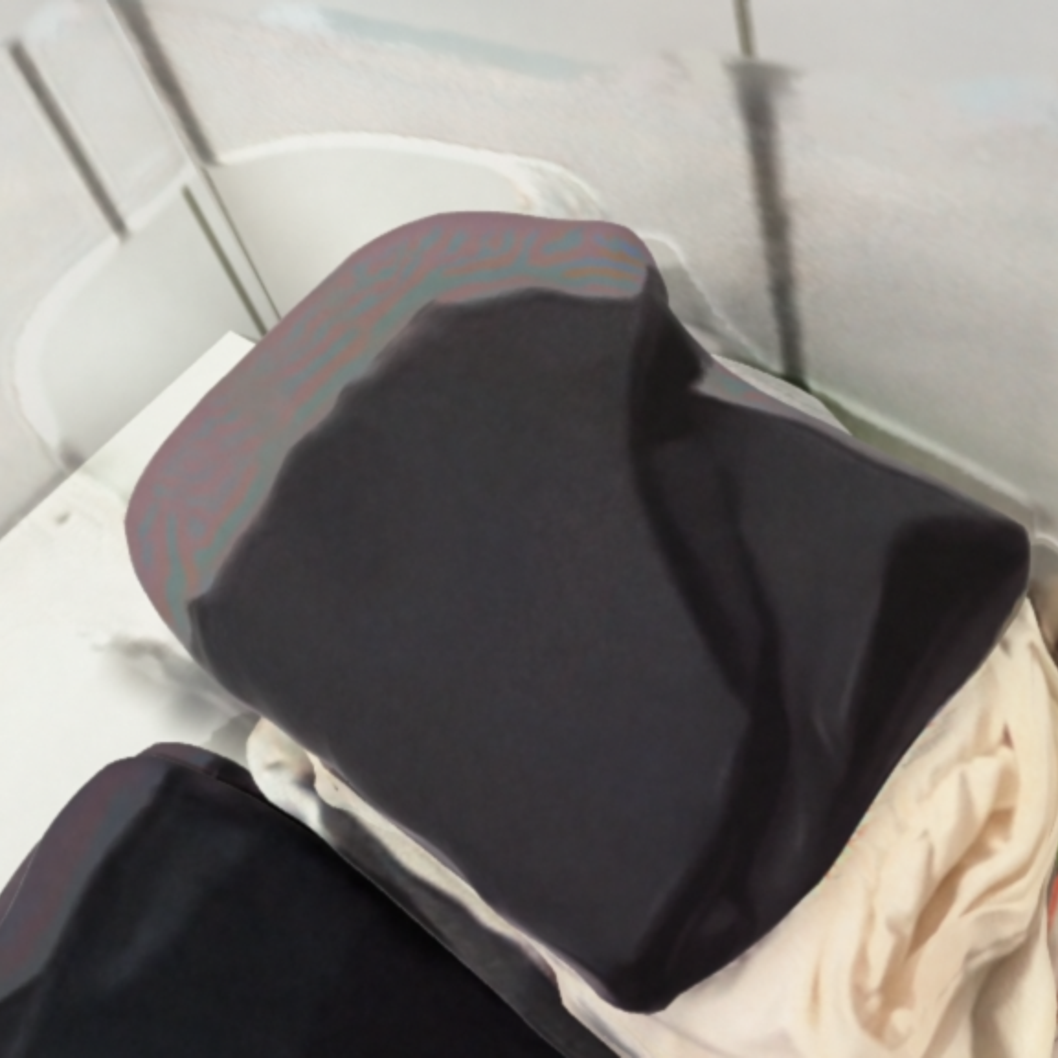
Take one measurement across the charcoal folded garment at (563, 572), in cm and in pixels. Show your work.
Actual size ≈ 13.8 cm
Opposite edges: (373, 809), (728, 369)
Apparent size = sqrt((728 - 373)^2 + (809 - 369)^2) = 565 px
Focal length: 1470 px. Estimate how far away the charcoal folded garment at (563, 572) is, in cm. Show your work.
Depth = focal length * actual size / apparent size = 1470 * 13.8 / 565 = 35.9 cm
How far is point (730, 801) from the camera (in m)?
0.316
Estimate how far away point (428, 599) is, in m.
0.354
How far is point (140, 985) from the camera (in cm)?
42.7
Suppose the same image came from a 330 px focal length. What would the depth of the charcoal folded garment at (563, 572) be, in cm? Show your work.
Depth = focal length * actual size / apparent size = 330 * 13.8 / 565 = 8.1 cm
